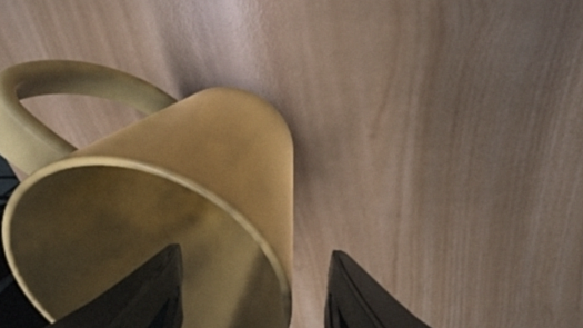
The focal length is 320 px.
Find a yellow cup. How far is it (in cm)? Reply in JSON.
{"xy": [167, 164], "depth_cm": 7.4}
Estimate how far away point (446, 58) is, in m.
0.142
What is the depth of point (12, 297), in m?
1.018
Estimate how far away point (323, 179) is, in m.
0.179
